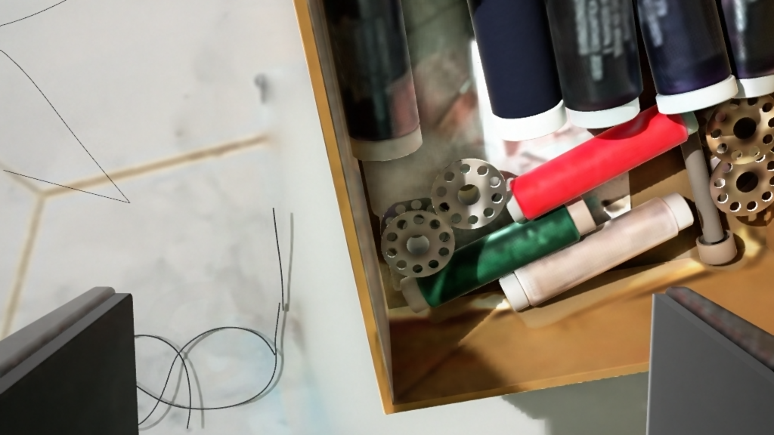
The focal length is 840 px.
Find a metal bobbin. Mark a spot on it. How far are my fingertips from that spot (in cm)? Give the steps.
Where the fingertips would meet: at (390, 371), depth ≈ 14.6 cm
Metal bobbin: at (462, 207), depth ≈ 23.2 cm
Forward = object depth - fingertip depth = 23.2 - 14.6 = 8.6 cm
Right of the fingertips ≈ 2.0 cm
Down from the fingertips ≈ -2.9 cm
Distance = √(forward² + right² + down²) = √(8.6² + 2.0² + (-2.9)²) = 9.3 cm
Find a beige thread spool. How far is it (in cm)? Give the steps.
Pixel: (549, 282)
Opposite edges: (506, 296), (688, 205)
Span in the image = √((688 - 506)² + (296 - 205)²) = 203 px
Physical span ≈ 5.7 cm
Depth = focal length · physical span / span in the image = 840 · 5.7 / 203 = 23.6 cm
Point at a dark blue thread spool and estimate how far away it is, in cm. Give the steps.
Pixel: (525, 107)
Opposite edges: (483, 73), (555, 59)
Span in the image = √((555 - 483)² + (73 - 59)²) = 73 px
Physical span ≈ 1.9 cm
Depth = focal length · physical span / span in the image = 840 · 1.9 / 73 = 21.9 cm
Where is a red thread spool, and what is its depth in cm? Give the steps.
Pixel: (590, 156)
Opposite edges: (589, 139), (610, 179)
Span in the image = √((610 - 589)² + (179 - 139)²) = 45 px
Physical span ≈ 1.2 cm
Depth = focal length · physical span / span in the image = 840 · 1.2 / 45 = 22.4 cm
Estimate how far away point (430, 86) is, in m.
0.23
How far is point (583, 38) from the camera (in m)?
0.21
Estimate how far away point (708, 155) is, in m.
0.24
